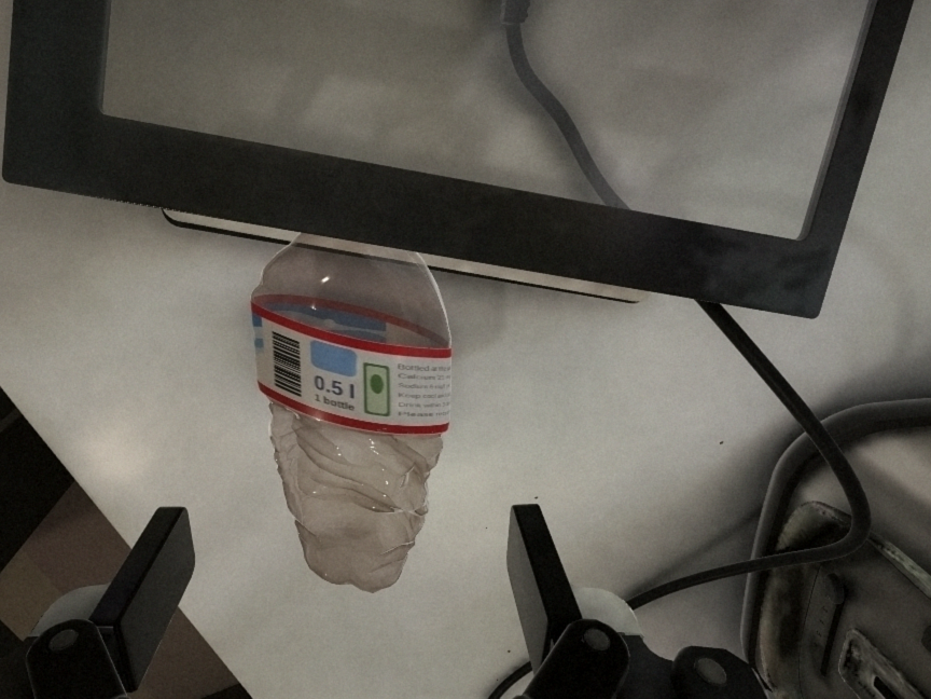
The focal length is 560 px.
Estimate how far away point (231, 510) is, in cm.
29.2
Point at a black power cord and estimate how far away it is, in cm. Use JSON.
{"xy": [795, 402], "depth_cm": 19.6}
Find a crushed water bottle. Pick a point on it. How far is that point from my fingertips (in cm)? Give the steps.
Where the fingertips would meet: pixel (352, 500), depth: about 16.3 cm
Crushed water bottle: pixel (356, 483), depth: about 22.8 cm
Forward = object depth - fingertip depth = 22.8 - 16.3 = 6.5 cm
Right of the fingertips: about -0.3 cm
Down from the fingertips: about 1.6 cm
Straight-line distance = sqrt(forward^2 + right^2 + down^2) = sqrt(6.5^2 + (-0.3)^2 + 1.6^2) = 6.7 cm
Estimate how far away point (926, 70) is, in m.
0.224
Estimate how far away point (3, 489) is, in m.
0.568
